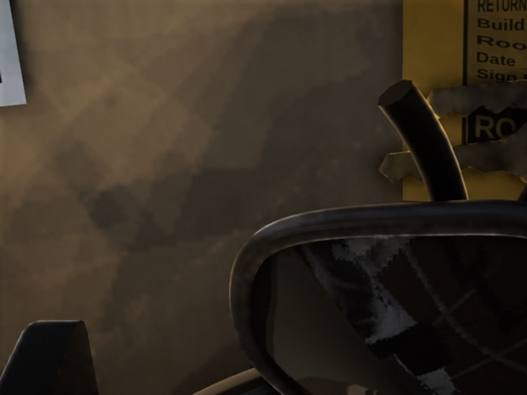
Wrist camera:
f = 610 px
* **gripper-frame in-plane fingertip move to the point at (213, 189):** Left by 2.4cm / down by 1.5cm
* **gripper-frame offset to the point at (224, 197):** Left by 2.1cm / down by 1.7cm / forward by 7.4cm
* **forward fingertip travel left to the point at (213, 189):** 7.4cm
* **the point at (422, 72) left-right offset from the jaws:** Right by 3.3cm
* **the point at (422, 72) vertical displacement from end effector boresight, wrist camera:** Up by 1.0cm
